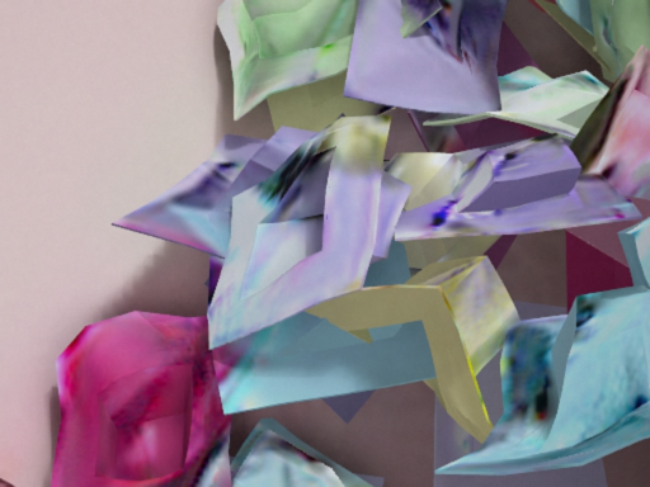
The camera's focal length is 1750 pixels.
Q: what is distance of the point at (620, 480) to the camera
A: I'd say 425 mm.
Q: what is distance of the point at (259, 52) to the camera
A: I'd say 447 mm.
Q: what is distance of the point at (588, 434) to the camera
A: I'd say 341 mm.
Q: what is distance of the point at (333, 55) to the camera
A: I'd say 428 mm.
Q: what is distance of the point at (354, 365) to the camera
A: I'd say 393 mm.
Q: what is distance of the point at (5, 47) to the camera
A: I'd say 457 mm.
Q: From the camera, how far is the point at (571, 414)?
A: 343 mm or so.
